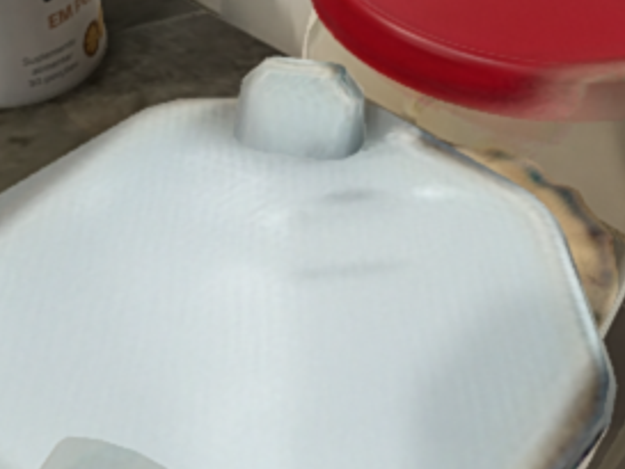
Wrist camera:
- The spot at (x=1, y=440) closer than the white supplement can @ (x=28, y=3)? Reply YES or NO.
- YES
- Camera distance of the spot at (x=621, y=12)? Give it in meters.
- 0.185 m
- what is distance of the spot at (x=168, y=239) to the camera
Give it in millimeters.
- 115 mm
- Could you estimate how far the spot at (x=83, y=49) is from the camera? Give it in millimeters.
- 385 mm
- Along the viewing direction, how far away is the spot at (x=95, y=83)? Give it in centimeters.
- 39.5 cm
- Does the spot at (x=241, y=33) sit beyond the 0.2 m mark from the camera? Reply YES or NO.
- YES
